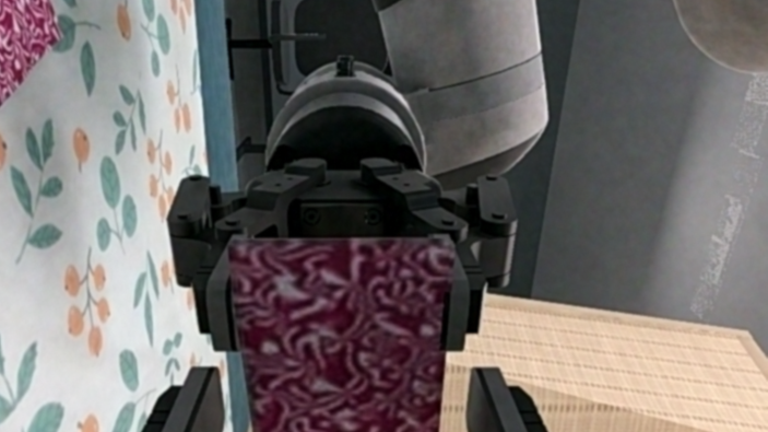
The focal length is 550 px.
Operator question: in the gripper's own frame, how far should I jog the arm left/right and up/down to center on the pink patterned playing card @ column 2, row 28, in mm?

Shift 170 millimeters left and 87 millimeters up.

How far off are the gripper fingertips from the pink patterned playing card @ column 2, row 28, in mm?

Approximately 258 millimeters.

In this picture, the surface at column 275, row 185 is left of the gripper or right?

left

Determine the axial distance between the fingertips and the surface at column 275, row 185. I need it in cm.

Still 7 centimeters.

